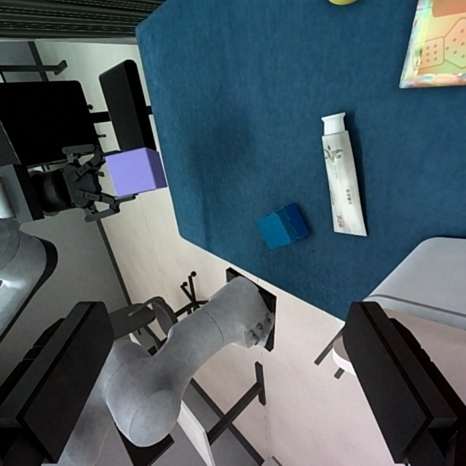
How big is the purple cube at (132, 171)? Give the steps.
True span ≈ 9.5 cm
Opposite edges: (111, 177), (162, 165)
Span in the image = √((162 − 111)² + (177 − 165)²) = 52 px
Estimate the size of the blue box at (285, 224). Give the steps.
True span ≈ 8.0 cm
Opposite edges: (263, 236), (301, 217)
Span in the image = √((301 − 263)² + (236 − 217)²) = 42 px
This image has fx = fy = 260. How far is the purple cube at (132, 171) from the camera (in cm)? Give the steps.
Distance = focal length × true span / span in the image = 260 × 9.5 / 52 = 47.5 cm
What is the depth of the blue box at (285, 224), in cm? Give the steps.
Distance = focal length × true span / span in the image = 260 × 8.0 / 42 = 49.5 cm
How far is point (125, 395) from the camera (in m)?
0.438
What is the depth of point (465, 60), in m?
0.224
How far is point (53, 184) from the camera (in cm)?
43.9
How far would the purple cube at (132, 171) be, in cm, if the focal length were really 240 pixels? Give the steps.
Distance = focal length × true span / span in the image = 240 × 9.5 / 52 = 43.8 cm
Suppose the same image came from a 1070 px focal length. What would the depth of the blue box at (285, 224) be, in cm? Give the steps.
Distance = focal length × true span / span in the image = 1070 × 8.0 / 42 = 203.8 cm
